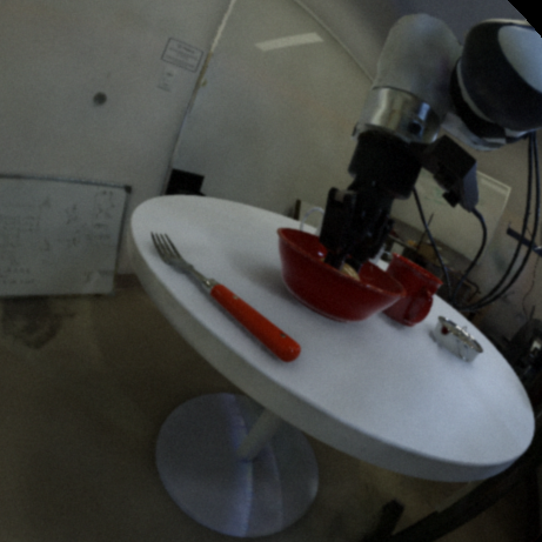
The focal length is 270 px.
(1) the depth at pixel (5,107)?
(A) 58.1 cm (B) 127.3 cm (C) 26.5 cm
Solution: (A)
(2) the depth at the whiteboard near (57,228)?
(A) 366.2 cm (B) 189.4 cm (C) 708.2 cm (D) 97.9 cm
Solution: (D)
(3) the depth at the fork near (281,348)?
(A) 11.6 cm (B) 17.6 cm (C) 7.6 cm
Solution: (B)
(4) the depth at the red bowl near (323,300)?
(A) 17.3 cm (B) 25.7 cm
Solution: (B)
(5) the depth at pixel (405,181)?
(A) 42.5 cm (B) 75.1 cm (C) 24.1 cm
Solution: (C)
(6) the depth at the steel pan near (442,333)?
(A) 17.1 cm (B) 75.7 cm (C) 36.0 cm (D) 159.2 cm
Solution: (C)
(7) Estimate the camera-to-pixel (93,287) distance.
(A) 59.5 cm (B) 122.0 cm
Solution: (B)
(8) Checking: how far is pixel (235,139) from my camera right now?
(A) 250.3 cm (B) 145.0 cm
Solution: (B)
